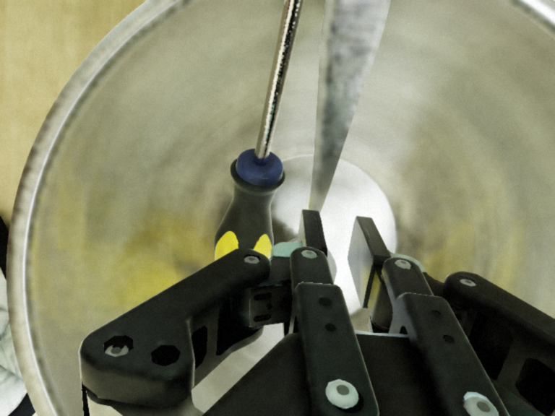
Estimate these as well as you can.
### Tell me the along-axis distance from the gripper's tips to the screwdriver at [254, 165]. Give it in centimeters. Number only.
0.7

### Tell me if the screwdriver at [254, 165] is further right than the fingers. Reply YES or NO.
NO

### is pixel [214, 122] left of the jaws
Reply YES or NO.
YES

### Find: distance between gripper tips and pixel [426, 258]. Give it in centimeters. Number only.
9.0

